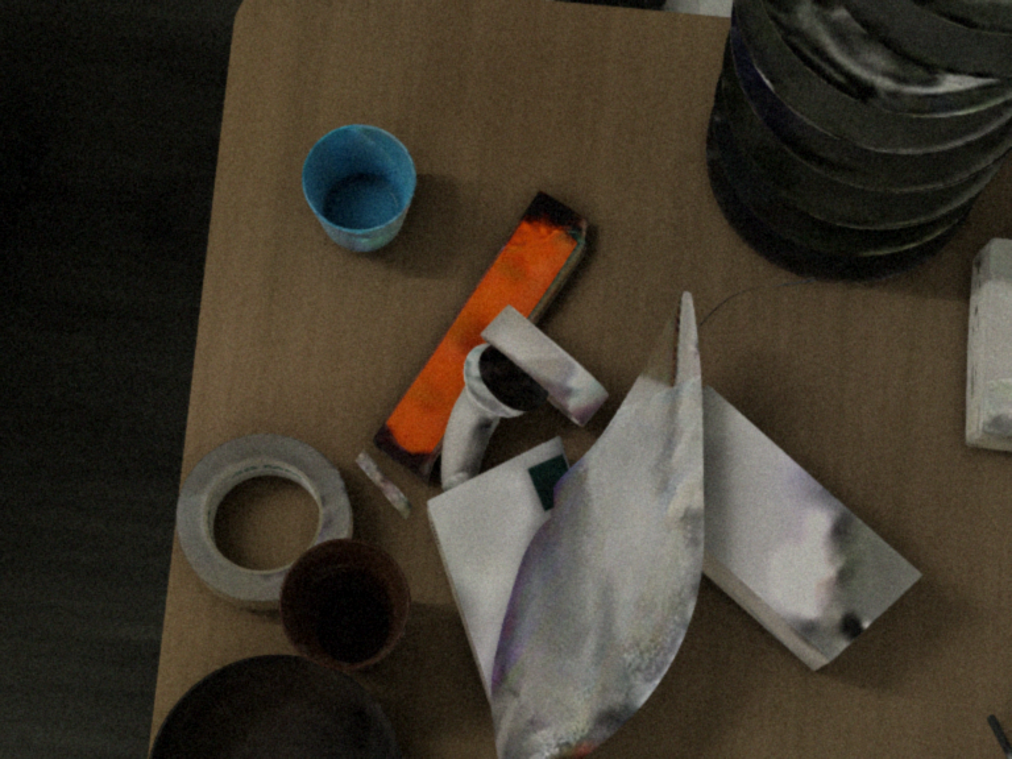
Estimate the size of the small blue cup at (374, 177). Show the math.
Physical size ≈ 7.7 cm
Endpoints: (315, 214), (410, 155)
Size in the image = sqrt((410 - 315)^2 + (214 - 155)^2) = 112 px
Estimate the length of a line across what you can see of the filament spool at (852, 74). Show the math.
Physical size ≈ 16.1 cm
Endpoints: (739, 23), (984, 133)
Size in the image = sqrt((984 - 739)^2 + (133 - 23)^2) = 269 px
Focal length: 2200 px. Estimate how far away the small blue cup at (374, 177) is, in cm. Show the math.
Distance from the camera = focal length * physical size / size in the image = 2200 * 7.7 / 112 = 151.2 cm
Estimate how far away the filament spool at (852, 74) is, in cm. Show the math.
Distance from the camera = focal length * physical size / size in the image = 2200 * 16.1 / 269 = 131.7 cm
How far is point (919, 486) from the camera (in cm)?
154.6
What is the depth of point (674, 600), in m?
1.41
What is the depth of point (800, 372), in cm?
156.2
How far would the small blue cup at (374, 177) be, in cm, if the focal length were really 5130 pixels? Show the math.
Distance from the camera = focal length * physical size / size in the image = 5130 * 7.7 / 112 = 352.7 cm
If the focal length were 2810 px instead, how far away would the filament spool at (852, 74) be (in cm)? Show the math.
Distance from the camera = focal length * physical size / size in the image = 2810 * 16.1 / 269 = 168.2 cm
